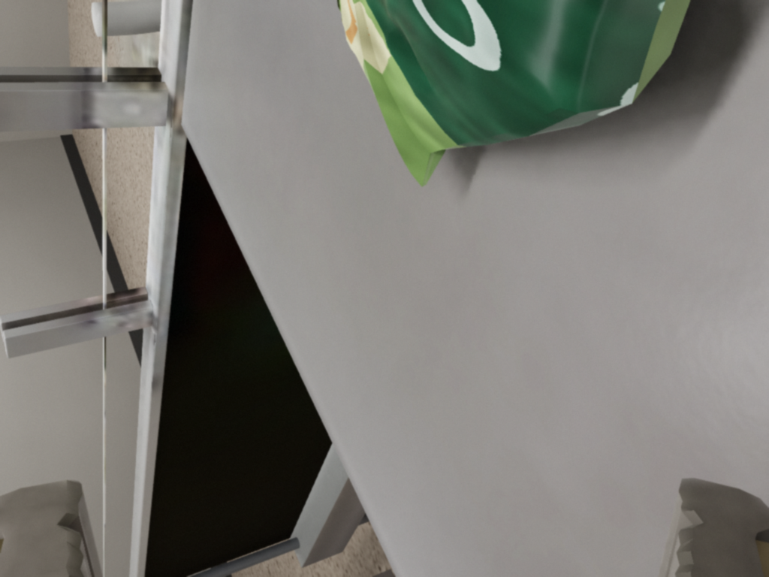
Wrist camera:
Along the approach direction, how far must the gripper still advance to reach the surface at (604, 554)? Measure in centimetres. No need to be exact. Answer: 12 cm ahead.
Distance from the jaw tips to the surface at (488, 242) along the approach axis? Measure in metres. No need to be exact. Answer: About 0.21 m.
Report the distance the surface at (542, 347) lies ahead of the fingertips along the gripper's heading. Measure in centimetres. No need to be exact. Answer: Looks like 17 cm.
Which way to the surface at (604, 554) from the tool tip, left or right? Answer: Easy: right.
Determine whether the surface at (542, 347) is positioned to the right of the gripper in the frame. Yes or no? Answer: yes
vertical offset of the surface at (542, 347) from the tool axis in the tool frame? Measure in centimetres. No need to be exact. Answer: In the end effector's frame, the vertical correction needed to align with the surface at (542, 347) is 7 cm down.
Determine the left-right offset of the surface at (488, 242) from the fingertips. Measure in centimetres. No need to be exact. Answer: 5 cm right to line up with the surface at (488, 242).
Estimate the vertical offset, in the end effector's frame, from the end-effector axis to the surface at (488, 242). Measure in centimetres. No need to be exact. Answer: The up/down offset of the surface at (488, 242) from the tool axis, in the end effector's frame, is 4 cm down.
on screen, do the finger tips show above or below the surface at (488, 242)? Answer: The finger tips appear below the surface at (488, 242) in the frame.
